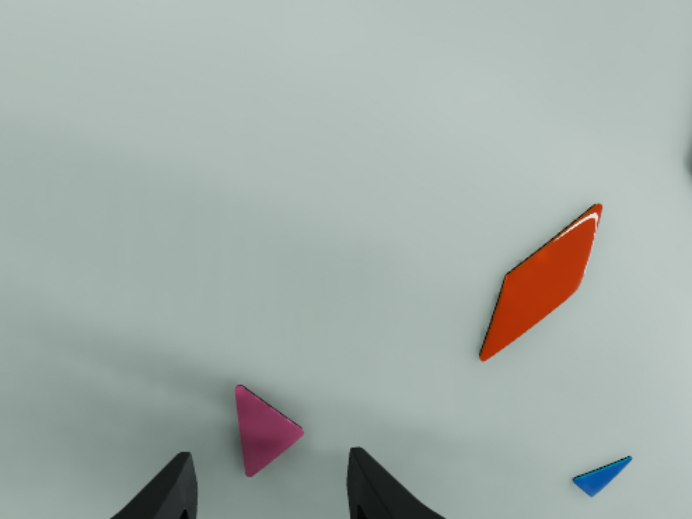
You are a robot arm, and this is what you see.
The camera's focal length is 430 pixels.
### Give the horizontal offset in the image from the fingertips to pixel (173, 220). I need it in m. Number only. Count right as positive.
-0.024

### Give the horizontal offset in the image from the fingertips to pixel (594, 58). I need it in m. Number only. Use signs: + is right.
+0.096

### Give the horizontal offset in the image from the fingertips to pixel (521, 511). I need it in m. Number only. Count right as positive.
+0.114

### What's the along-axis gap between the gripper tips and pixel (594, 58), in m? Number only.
0.028

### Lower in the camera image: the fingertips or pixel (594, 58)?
the fingertips

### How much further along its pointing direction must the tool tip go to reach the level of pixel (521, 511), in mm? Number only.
26

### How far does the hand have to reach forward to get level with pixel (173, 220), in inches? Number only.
1.1

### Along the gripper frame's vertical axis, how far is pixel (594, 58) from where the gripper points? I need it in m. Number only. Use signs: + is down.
-0.113

